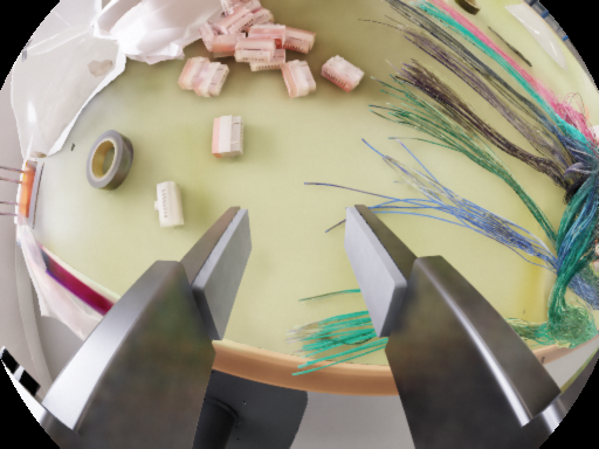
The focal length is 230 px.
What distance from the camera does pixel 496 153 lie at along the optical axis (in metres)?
0.169

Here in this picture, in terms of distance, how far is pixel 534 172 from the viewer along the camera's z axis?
0.169m

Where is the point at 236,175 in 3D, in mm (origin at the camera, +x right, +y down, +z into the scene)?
(-48, -38, 167)

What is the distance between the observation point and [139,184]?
0.167 meters

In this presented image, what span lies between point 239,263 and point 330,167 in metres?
0.121

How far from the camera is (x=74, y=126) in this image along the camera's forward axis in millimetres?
168

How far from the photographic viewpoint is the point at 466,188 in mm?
168

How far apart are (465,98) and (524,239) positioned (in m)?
0.168

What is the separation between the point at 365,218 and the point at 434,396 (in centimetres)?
5.7

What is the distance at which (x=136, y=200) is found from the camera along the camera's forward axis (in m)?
0.167

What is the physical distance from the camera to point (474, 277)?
0.167 meters

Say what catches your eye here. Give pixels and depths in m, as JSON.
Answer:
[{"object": "dark grey tape roll", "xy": [118, 140], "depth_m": 0.151}, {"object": "connector housing", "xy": [220, 48], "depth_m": 0.154}]

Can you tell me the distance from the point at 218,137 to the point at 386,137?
0.441ft

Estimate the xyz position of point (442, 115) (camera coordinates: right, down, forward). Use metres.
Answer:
(0.134, -0.102, 0.165)

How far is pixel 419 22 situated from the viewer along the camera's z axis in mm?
170
